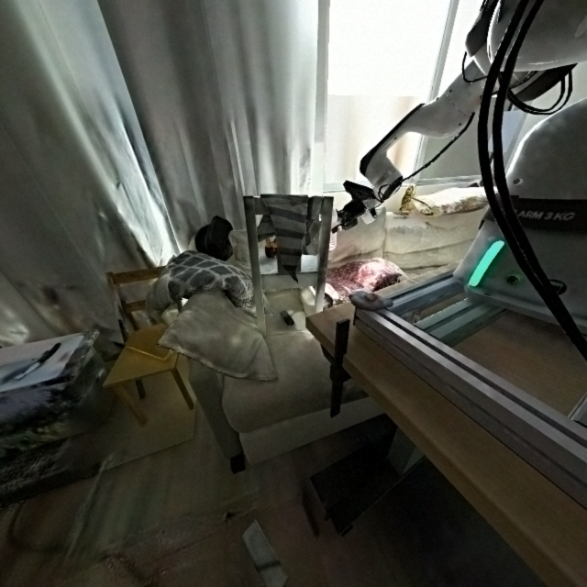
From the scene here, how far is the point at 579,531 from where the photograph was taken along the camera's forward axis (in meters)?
0.142

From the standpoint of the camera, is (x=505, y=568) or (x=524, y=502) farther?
(x=505, y=568)

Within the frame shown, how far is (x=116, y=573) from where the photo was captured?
622 mm

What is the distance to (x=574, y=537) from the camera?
0.459 ft

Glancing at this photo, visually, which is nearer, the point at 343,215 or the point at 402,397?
the point at 402,397

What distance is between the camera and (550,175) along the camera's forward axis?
0.799 feet

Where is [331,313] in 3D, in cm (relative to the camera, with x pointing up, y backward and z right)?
(-3.8, -38.6, 7.3)

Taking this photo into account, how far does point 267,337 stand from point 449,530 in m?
0.879

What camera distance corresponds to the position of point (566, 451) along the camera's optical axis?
0.495 ft

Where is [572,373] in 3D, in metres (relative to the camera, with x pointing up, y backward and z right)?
(-0.099, -0.247, 0.344)

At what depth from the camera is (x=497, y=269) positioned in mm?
301

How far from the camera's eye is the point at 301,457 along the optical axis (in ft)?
2.808

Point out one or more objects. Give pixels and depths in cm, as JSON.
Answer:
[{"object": "wooden chair", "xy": [150, 363], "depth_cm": 91.2}, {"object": "floral textile", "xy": [473, 200], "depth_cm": 120.2}, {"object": "grey patterned cushion", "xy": [193, 272], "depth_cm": 74.2}, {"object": "beige cushion", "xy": [230, 345], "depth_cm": 59.4}, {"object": "grey striped towel", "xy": [291, 225], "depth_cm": 57.6}, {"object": "grey chair", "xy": [306, 276], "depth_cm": 71.7}]

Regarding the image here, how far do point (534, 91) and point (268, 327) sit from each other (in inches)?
38.06

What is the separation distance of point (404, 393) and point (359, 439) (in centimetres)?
86.9

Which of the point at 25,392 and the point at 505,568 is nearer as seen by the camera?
the point at 505,568

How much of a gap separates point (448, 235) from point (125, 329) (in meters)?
1.995

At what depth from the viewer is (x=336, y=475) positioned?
710 millimetres
